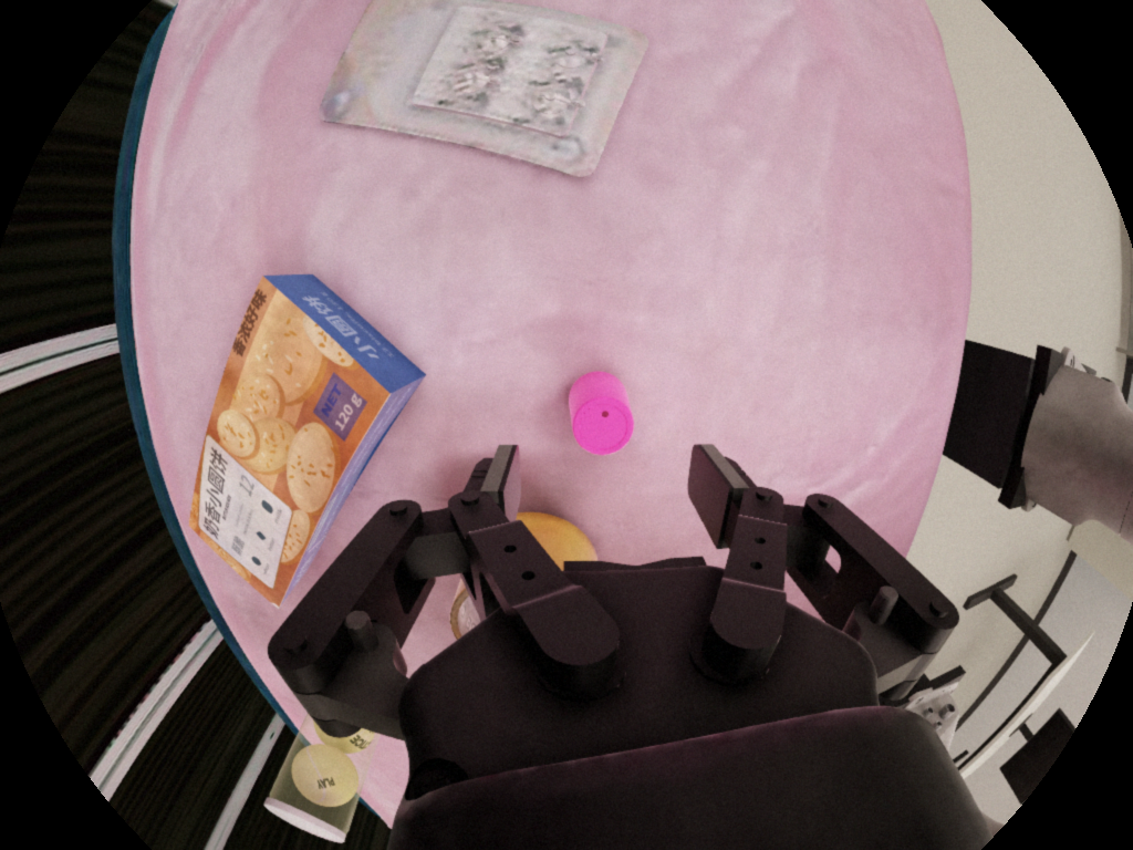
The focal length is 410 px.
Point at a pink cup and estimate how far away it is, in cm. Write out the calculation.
Location: (605, 429)
Opposite edges: (571, 417), (630, 408)
Apparent size = √((630 − 571)² + (417 − 408)²) = 60 px
True size ≈ 2.6 cm
Depth = focal length × true size / apparent size = 410 × 2.6 / 60 = 17.8 cm
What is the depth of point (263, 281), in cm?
15.3
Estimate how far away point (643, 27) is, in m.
0.150
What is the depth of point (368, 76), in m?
0.155
